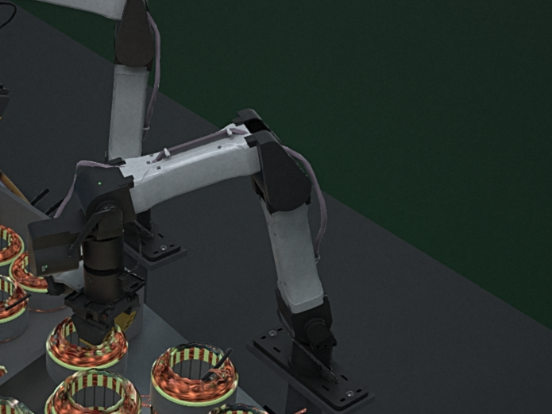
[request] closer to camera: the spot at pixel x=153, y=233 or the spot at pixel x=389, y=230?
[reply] spot at pixel x=153, y=233
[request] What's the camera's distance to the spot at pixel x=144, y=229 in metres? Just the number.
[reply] 2.22
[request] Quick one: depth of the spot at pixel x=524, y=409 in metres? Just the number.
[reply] 3.08
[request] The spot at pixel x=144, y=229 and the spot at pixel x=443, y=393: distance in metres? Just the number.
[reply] 1.16
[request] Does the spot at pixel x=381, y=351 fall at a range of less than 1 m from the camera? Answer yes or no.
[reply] no
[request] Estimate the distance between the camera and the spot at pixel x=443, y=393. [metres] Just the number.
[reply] 3.10
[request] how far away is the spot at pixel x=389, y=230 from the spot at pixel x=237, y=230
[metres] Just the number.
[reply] 0.43
